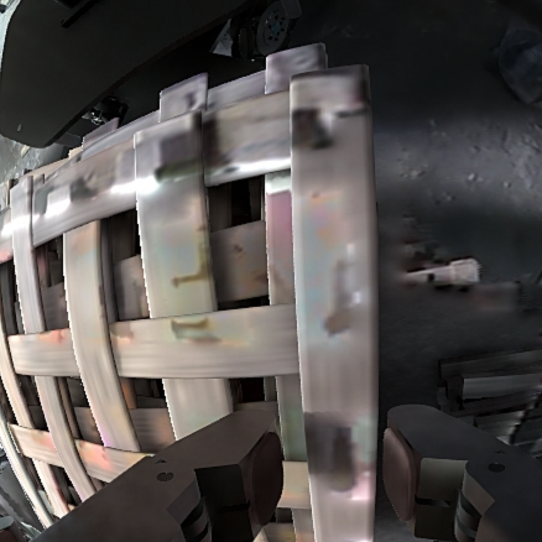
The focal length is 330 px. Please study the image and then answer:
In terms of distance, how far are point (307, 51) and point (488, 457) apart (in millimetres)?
172

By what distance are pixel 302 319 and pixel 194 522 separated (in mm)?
80

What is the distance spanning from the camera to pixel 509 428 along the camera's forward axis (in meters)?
0.220

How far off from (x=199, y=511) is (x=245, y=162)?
0.126 m

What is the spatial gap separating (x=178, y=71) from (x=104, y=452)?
1.489ft

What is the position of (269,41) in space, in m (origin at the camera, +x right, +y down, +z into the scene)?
(-0.020, -0.349, 0.420)

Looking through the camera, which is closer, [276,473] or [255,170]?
[276,473]

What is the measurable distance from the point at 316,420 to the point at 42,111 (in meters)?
0.467

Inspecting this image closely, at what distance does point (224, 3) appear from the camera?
9.94 inches

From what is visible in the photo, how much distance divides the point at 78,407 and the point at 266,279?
179 millimetres

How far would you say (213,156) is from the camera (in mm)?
137

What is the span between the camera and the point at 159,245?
0.146 m

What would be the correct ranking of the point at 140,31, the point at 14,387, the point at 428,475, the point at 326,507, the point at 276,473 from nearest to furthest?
the point at 428,475 → the point at 276,473 → the point at 326,507 → the point at 14,387 → the point at 140,31

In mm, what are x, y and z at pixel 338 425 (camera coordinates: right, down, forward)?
(26, 62, 121)

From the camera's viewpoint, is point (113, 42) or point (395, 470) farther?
point (113, 42)

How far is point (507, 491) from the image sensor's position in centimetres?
4.7

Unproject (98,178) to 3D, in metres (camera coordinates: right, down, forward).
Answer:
(-0.092, -0.049, 0.154)

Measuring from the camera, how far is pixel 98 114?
1.440 ft

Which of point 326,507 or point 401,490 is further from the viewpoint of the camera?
point 326,507

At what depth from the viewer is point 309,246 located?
0.390 ft

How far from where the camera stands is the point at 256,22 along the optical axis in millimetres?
376

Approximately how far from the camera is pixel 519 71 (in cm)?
37.3

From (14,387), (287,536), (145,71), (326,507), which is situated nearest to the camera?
(326,507)
